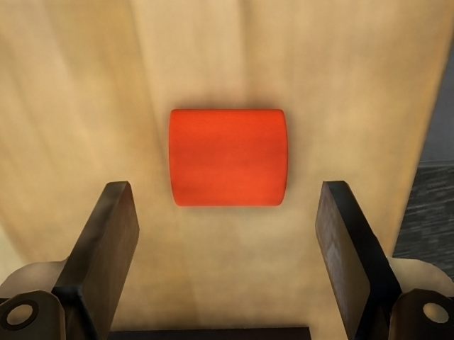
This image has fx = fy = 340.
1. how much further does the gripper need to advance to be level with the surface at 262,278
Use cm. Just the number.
2.7
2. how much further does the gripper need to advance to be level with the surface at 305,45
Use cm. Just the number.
2.6
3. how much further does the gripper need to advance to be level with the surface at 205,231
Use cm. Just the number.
2.7
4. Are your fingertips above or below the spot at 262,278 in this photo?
above
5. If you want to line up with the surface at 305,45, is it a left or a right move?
right
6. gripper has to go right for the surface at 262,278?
yep
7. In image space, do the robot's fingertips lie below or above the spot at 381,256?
above
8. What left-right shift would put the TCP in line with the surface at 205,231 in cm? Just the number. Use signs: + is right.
-1.0
